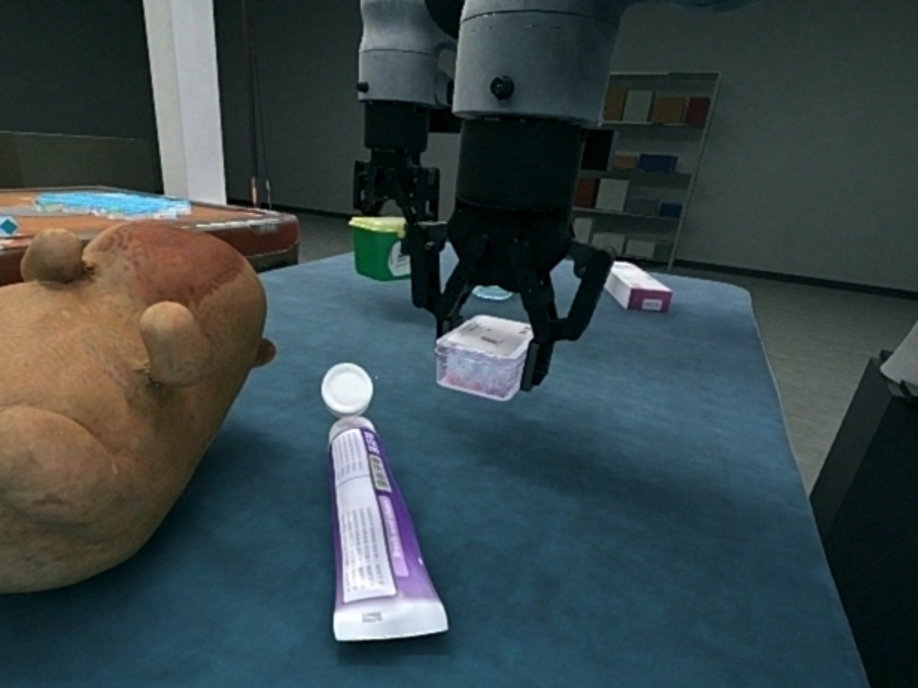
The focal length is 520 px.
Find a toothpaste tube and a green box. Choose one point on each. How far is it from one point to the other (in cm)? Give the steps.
Toothpaste tube: pixel (386, 585), depth ≈ 22.6 cm
Green box: pixel (377, 256), depth ≈ 61.5 cm
Offset in the image plane ≈ 23.0 cm
Depth offset = 61.5 − 22.6 = 38.9 cm
Distance = √(offset in the image plane² + depth offset²) = √(23.0² + 38.9²) = 45.2 cm
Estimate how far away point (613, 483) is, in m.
0.346
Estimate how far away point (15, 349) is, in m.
0.206
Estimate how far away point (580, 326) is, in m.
0.326
